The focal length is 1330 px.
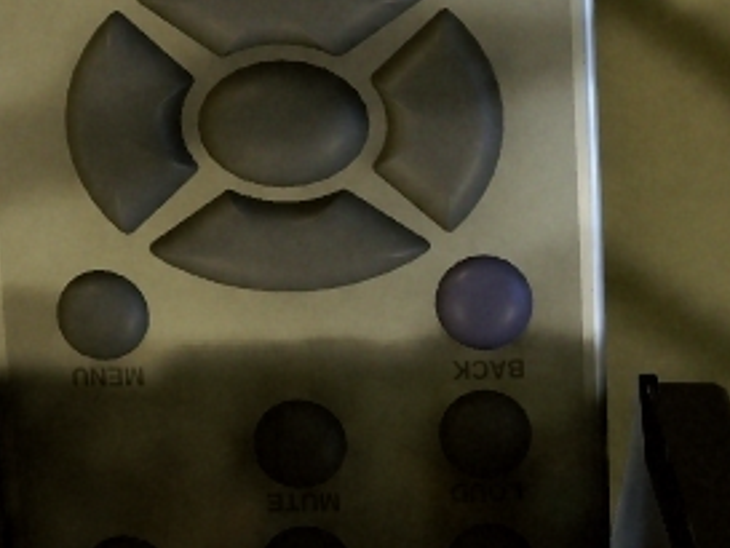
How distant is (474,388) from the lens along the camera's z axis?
10.0cm

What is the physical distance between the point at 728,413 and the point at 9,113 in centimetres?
5.6

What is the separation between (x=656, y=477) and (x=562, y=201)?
21 mm

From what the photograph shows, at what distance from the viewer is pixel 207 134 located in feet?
0.311

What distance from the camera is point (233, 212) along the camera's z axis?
96 mm

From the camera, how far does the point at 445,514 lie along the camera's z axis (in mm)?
102

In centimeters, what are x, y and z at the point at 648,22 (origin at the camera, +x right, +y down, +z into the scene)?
(2.9, -2.5, 13.4)

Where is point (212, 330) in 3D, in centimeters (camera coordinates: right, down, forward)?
(-1.1, 0.4, 9.9)

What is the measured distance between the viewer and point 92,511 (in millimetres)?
102

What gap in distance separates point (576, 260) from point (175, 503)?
3.6 centimetres

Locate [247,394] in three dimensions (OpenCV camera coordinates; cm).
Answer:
(-0.9, 0.9, 10.0)

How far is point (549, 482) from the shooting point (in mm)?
102

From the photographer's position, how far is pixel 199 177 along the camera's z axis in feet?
0.318

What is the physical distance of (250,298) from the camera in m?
0.099

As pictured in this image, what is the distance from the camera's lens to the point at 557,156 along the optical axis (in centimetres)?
9.7

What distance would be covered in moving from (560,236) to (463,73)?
1.4 centimetres
